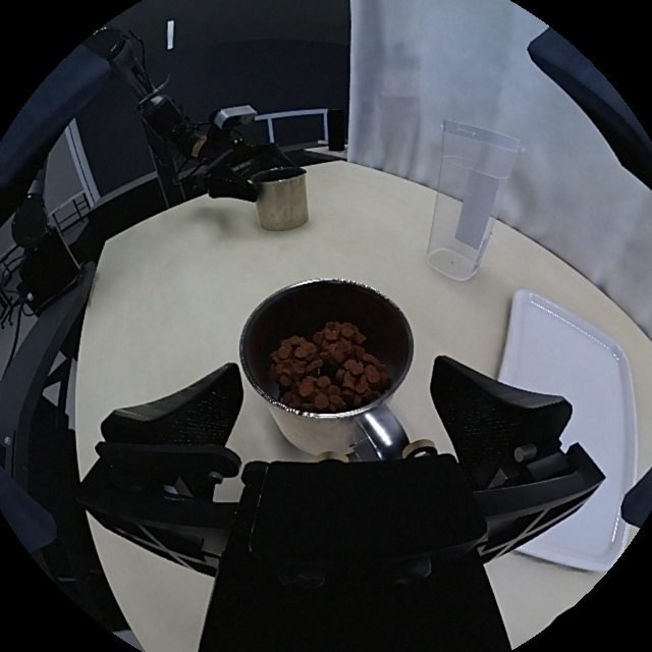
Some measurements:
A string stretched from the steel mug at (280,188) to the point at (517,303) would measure 0.32 m.
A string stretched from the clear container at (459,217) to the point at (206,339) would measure 0.27 m.
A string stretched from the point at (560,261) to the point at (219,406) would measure 0.52 m.
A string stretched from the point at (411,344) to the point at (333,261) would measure 0.20 m.
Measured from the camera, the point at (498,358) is 0.20 m away.
